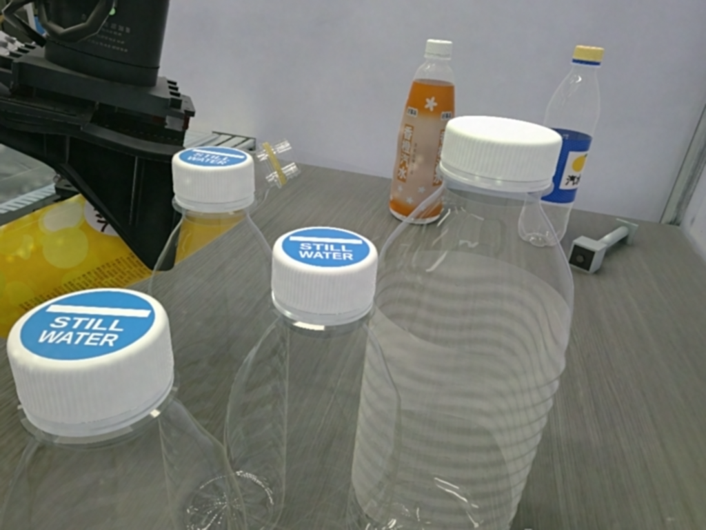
Seen from the camera, point [58, 280] lies at a depth of 11.9 inches.
From where the picture was taken, point [80, 107] is about 11.0 inches away.
Weighing the yellow bottle cap at pixel [582, 53] against point [62, 348] for camera distance, the nearer is point [62, 348].
The yellow bottle cap at pixel [582, 53] and point [80, 107] are 19.8 inches apart.
Looking through the camera, point [127, 85] is about 10.7 inches away.
Seen from the camera, point [667, 270] lies at a depth of 24.5 inches.
